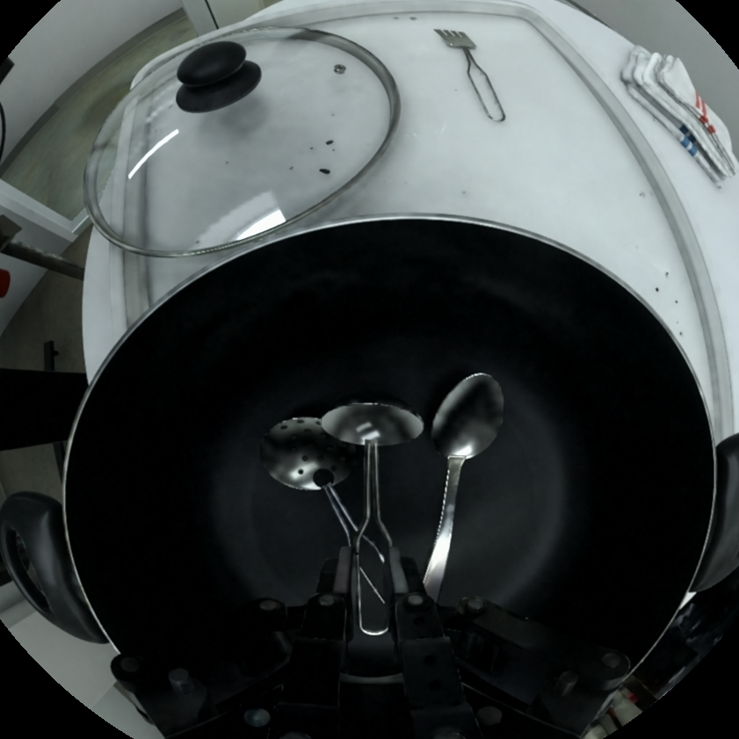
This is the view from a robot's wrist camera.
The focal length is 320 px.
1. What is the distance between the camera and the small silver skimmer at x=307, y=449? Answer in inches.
It's 6.4 inches away.
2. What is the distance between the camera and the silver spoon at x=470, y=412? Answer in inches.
It's 6.0 inches away.
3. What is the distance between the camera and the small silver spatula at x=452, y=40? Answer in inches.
It's 6.5 inches away.
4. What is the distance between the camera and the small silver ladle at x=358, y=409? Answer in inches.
It's 5.0 inches away.
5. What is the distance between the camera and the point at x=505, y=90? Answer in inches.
It's 6.7 inches away.
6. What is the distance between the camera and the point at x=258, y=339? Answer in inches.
It's 5.0 inches away.
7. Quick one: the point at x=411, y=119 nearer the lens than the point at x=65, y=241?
yes
